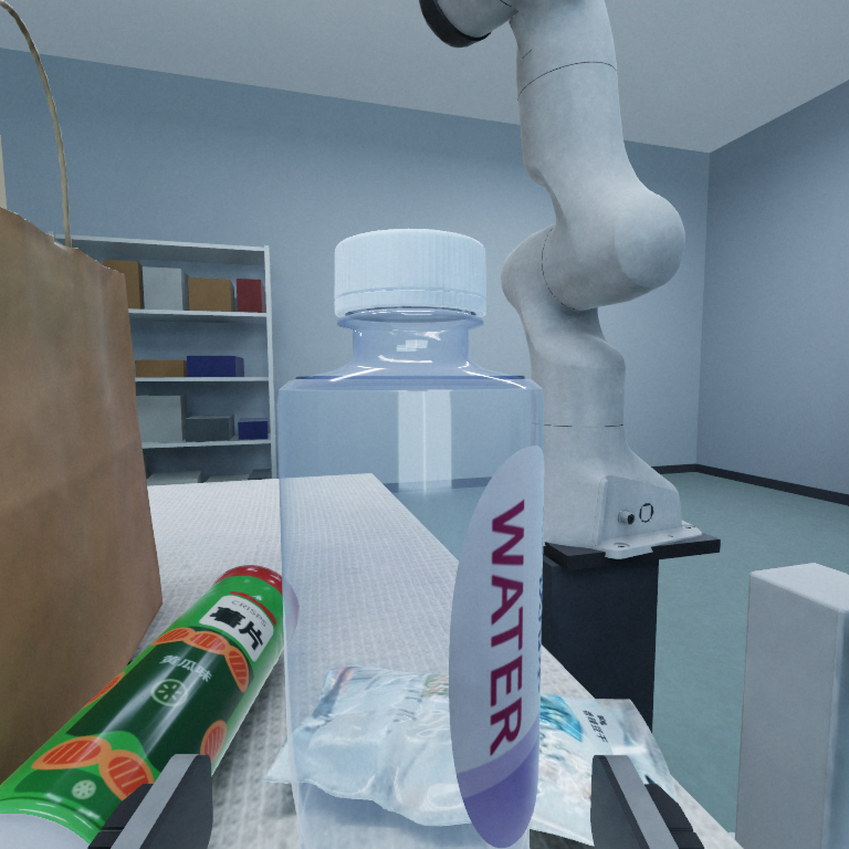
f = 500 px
Camera view: the point at column 152, row 690 left or right of the gripper?
Answer:
Left
how much do we shift the wrist sideways to center the fingers on the point at column 29, row 813
(Unit: cm)
Answer:
12.1 centimeters to the left
Work out how far the gripper fingertips are from the point at column 612, row 736. (Unit: cm)
Answer:
20.9 centimeters
Along the gripper's axis, how far is the point at column 29, row 813 ahead of the jaws? (Unit: cm)
Answer:
3.8 centimeters
Identify whether the end effector should move up or down in the wrist image to point at the point at column 29, row 813.
Answer:
Down
Report the depth value at the point at column 152, row 690. (Unit: cm)
Answer:
22.3 centimeters
